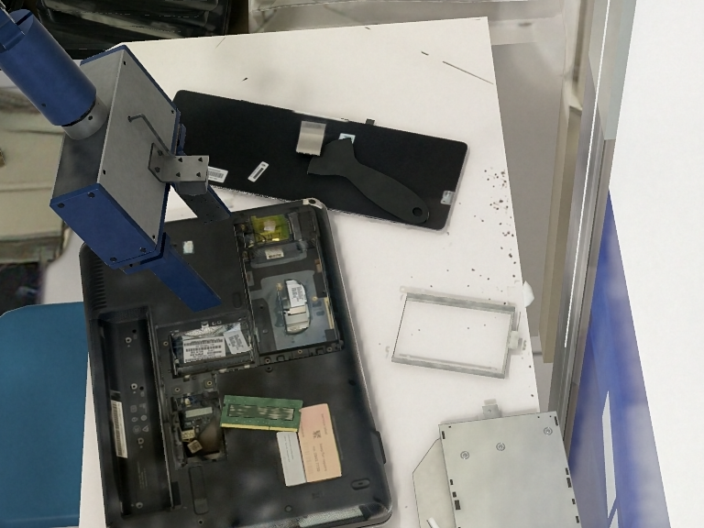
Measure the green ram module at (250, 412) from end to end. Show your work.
Physical size ≈ 6.5 cm
Edges: (221, 410), (300, 416)
Size in pixels = √((300 − 221)² + (416 − 410)²) = 79 px
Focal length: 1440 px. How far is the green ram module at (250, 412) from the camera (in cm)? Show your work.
Distance from the camera = focal length × physical size / size in pixels = 1440 × 6.5 / 79 = 118.5 cm
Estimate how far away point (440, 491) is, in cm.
116.8
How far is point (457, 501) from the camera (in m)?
1.155
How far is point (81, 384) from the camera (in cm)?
166.6
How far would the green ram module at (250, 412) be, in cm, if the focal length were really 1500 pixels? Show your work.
Distance from the camera = focal length × physical size / size in pixels = 1500 × 6.5 / 79 = 123.4 cm
